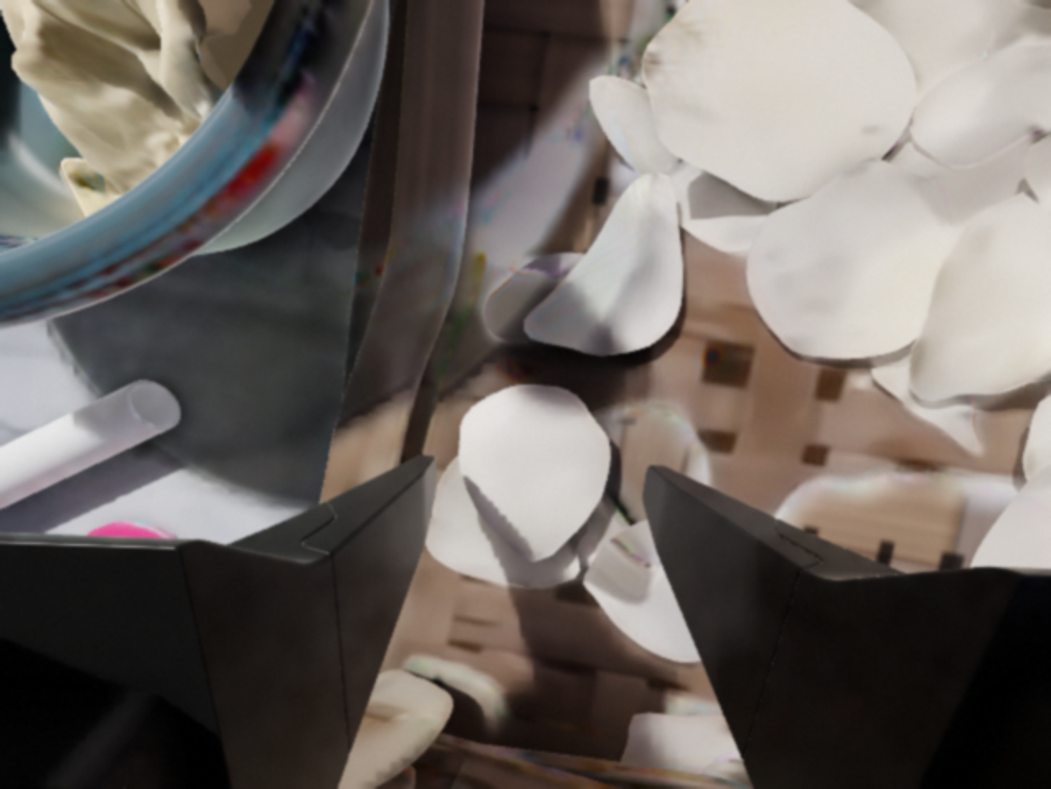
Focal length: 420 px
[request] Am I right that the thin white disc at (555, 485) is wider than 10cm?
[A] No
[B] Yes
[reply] A
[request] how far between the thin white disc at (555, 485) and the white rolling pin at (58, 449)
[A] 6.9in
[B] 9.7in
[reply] A
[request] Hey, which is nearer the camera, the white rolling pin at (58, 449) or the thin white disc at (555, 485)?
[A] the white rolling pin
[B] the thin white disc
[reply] B
